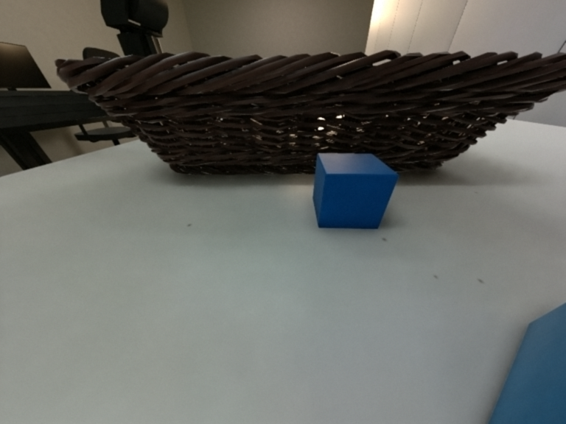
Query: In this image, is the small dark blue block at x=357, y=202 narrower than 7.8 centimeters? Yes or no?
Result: yes
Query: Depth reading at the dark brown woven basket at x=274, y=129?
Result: The dark brown woven basket at x=274, y=129 appears at a camera distance of 11.0 centimeters.
